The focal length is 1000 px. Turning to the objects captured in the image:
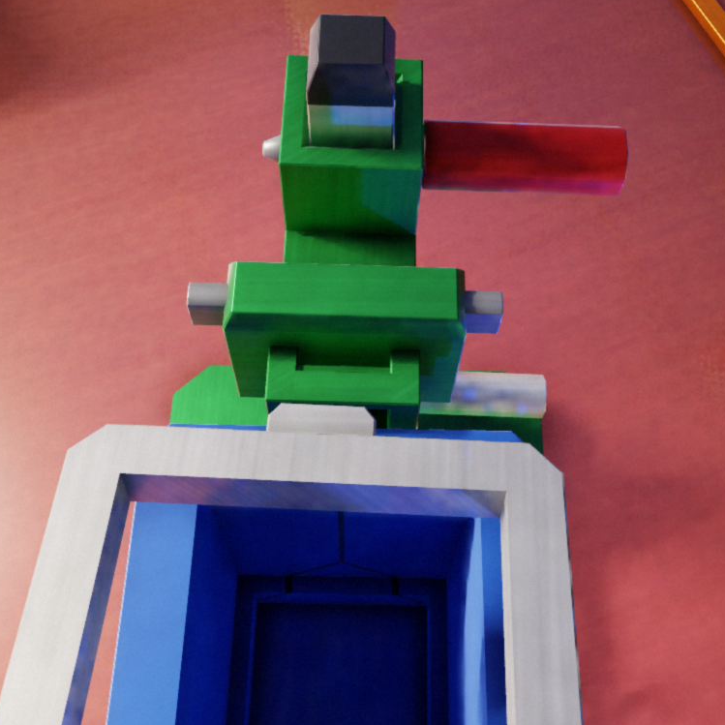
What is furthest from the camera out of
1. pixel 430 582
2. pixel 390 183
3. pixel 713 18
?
pixel 713 18

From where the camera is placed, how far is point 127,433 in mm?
123

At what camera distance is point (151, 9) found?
0.398 m

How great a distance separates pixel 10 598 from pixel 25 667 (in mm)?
200

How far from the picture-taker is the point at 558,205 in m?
0.354

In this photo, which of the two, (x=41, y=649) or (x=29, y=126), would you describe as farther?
(x=29, y=126)

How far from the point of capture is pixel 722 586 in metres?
0.292

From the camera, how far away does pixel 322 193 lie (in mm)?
172

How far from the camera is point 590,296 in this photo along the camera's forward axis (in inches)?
13.25

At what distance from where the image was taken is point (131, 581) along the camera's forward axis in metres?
0.148

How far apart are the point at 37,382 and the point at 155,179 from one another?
0.086 m

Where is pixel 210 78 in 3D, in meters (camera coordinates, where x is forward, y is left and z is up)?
(0.381, 0.058, 0.108)

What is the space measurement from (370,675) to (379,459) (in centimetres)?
10.3

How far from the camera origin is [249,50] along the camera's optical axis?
388 mm

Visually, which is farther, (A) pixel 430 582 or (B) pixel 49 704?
(A) pixel 430 582

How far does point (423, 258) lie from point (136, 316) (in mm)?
98

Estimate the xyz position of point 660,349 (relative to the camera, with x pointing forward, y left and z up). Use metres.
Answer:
(0.327, -0.098, 0.004)
